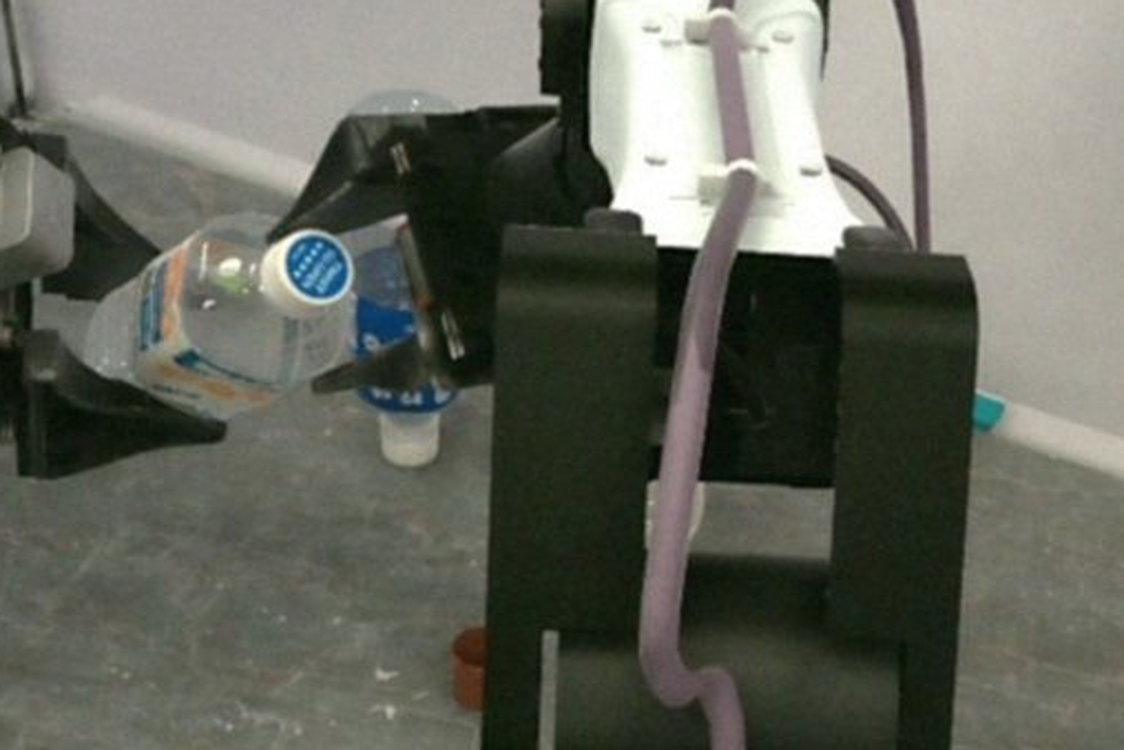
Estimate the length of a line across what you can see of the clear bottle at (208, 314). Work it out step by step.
True size ≈ 7.4 cm
Edges: (166, 252), (268, 402)
Size in pixels = √((268 − 166)² + (402 − 252)²) = 181 px
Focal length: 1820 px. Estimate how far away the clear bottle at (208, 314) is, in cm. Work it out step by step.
Distance from the camera = focal length × true size / size in pixels = 1820 × 7.4 / 181 = 74.4 cm
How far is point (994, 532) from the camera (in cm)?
102.8
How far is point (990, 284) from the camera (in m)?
1.102
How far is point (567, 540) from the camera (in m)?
0.339
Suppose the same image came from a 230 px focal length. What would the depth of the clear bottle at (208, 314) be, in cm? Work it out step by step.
Distance from the camera = focal length × true size / size in pixels = 230 × 7.4 / 181 = 9.4 cm
